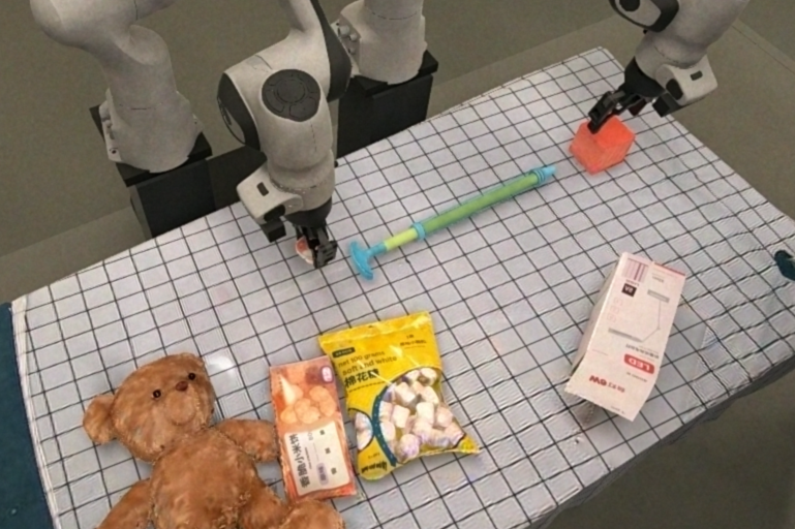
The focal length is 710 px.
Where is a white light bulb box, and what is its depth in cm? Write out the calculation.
Pixel: (625, 347)
Opposite edges: (588, 320), (664, 349)
Span in the image = √((664 − 588)² + (349 − 320)²) = 81 px
Physical span ≈ 12.5 cm
Distance from the camera = focal length × physical span ÷ span in the image = 710 × 12.5 ÷ 81 = 109.6 cm
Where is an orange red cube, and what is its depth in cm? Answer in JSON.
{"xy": [613, 139], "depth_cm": 126.3}
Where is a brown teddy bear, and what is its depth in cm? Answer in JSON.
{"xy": [205, 497], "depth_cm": 92.1}
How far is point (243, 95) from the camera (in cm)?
87.3
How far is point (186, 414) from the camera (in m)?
0.963
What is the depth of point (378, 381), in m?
1.036
